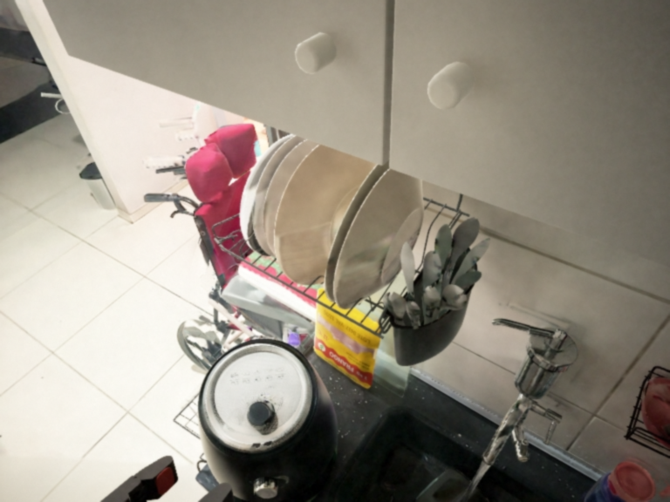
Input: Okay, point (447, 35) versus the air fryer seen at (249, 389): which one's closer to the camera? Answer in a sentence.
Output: Between point (447, 35) and the air fryer seen at (249, 389), the one that comes first in depth is point (447, 35).
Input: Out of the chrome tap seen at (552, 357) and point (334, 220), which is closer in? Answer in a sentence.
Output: Comparing the chrome tap seen at (552, 357) with point (334, 220), the nearer to the camera is point (334, 220).
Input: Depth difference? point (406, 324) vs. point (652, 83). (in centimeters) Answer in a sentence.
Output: The depth of point (406, 324) exceeds that of point (652, 83) by 47.3 cm.
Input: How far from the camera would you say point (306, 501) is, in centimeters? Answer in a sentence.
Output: The range from the camera to point (306, 501) is 95.0 cm.
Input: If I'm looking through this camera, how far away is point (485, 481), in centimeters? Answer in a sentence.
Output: From the viewpoint of this photo, point (485, 481) is 101.9 cm away.
